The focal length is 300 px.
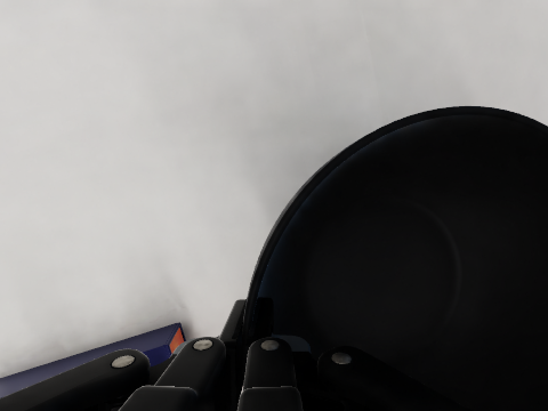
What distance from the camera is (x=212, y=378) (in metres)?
0.071

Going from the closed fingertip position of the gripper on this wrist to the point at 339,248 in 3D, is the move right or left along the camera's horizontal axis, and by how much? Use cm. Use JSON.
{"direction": "right", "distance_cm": 4.6}

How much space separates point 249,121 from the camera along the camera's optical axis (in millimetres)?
207

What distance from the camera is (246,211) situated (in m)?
0.210

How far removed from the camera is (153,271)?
0.682 ft

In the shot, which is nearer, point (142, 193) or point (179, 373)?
point (179, 373)

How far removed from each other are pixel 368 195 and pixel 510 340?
112 mm

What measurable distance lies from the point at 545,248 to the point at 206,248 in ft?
0.643

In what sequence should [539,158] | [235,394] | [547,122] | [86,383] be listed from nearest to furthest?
[86,383], [235,394], [539,158], [547,122]

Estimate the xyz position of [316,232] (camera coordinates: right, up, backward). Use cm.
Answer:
(2.5, -1.5, -16.9)

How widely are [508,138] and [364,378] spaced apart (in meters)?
0.114

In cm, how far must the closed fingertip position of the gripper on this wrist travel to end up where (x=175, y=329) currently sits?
9.8

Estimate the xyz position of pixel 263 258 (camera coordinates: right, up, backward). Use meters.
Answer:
(-0.003, -0.017, -0.096)

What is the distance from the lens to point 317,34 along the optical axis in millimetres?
207

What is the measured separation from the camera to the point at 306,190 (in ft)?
0.312

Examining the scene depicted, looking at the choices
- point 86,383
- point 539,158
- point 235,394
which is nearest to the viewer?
point 86,383

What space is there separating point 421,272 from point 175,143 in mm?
178

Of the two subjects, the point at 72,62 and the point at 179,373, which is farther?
the point at 72,62

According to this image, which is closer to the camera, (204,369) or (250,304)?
(204,369)

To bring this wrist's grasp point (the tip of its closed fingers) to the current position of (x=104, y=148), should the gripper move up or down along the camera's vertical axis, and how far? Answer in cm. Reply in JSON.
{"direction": "up", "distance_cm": 8.5}

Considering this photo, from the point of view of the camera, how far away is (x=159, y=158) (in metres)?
0.205

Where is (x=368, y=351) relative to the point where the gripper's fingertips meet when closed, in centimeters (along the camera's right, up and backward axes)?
(6.5, -3.9, -5.2)

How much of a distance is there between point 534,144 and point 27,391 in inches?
6.97

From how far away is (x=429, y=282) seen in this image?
7.09 inches

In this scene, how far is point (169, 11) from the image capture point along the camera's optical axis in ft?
0.657

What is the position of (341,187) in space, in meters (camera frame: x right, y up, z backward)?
(0.036, 0.009, -0.156)
